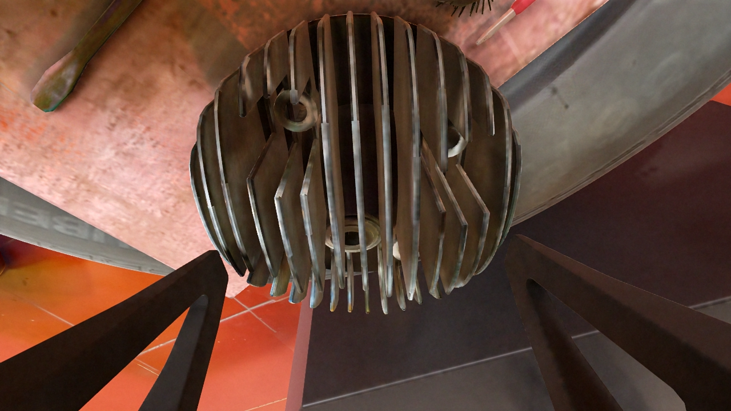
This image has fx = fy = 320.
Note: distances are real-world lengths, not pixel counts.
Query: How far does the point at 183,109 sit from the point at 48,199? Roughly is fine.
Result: 4 in
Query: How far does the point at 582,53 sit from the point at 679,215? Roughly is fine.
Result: 8 in
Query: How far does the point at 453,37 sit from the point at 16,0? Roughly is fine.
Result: 6 in
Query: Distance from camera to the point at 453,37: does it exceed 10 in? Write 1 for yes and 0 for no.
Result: 0
